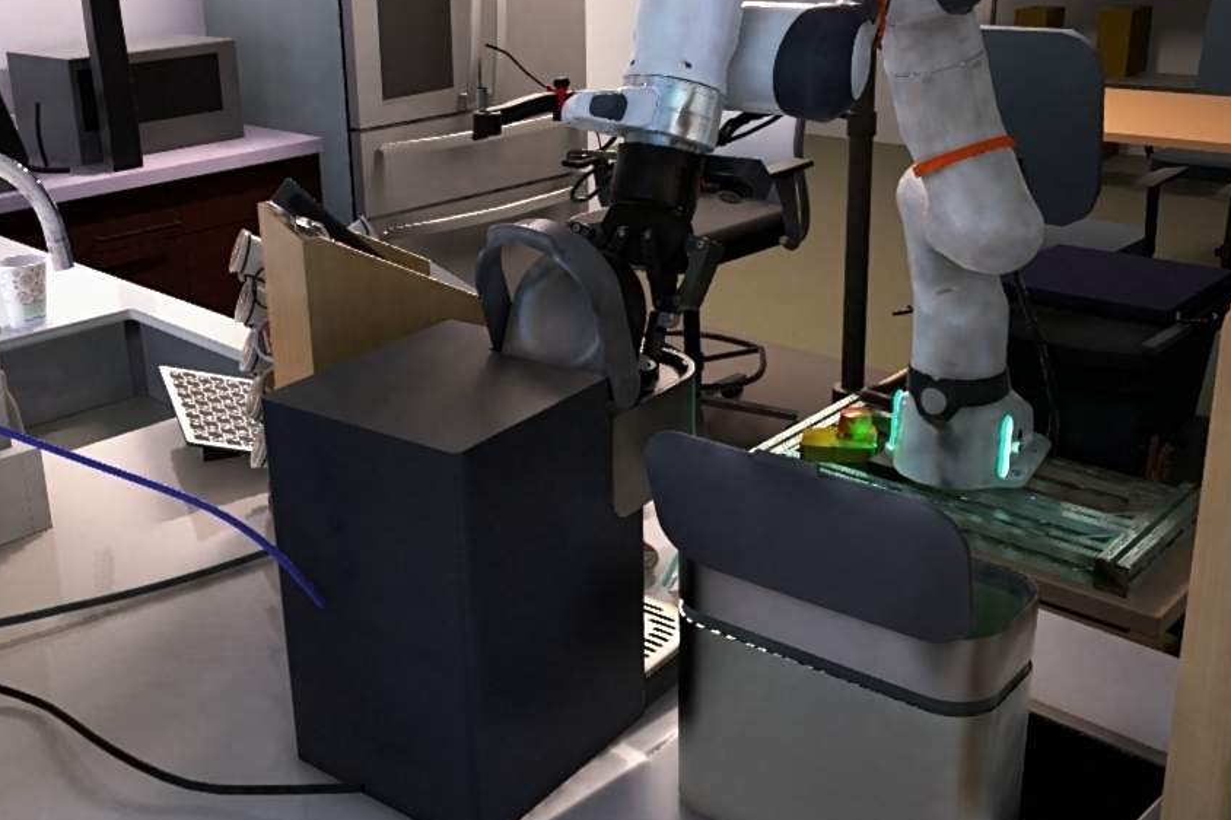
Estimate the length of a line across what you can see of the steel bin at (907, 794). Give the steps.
Physical size ~ 24.2 cm
Opposite edges: (678, 664), (1029, 697)
Size in the image = sqrt((1029 - 678)**2 + (697 - 664)**2) = 353 px
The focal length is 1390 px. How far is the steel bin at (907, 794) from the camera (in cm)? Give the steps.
Depth = focal length * physical size / size in the image = 1390 * 24.2 / 353 = 95.3 cm
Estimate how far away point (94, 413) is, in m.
2.436
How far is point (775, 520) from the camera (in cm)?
91.7
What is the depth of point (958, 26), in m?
1.554
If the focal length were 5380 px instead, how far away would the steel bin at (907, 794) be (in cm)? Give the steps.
Depth = focal length * physical size / size in the image = 5380 * 24.2 / 353 = 368.8 cm
